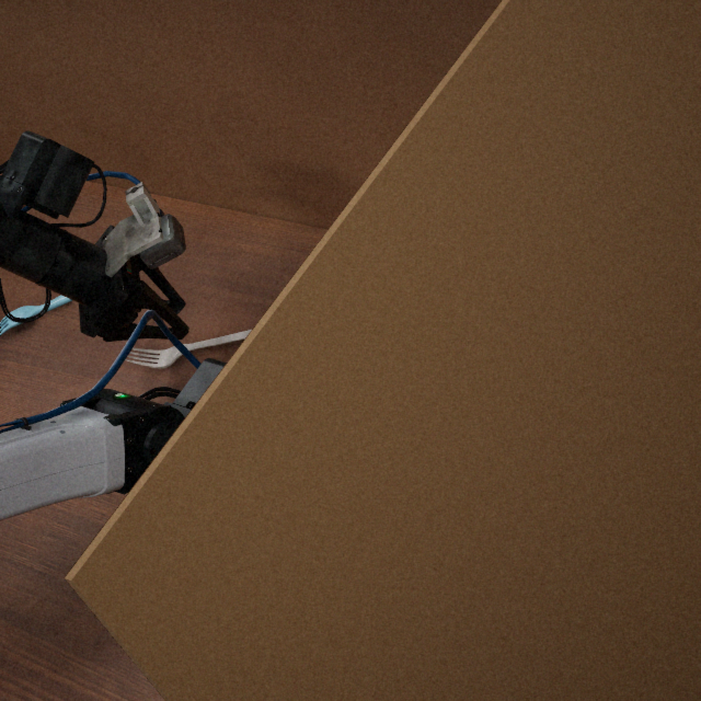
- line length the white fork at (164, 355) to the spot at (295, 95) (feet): 1
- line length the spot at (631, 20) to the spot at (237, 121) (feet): 4
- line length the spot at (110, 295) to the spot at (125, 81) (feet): 1
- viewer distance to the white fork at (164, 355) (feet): 7
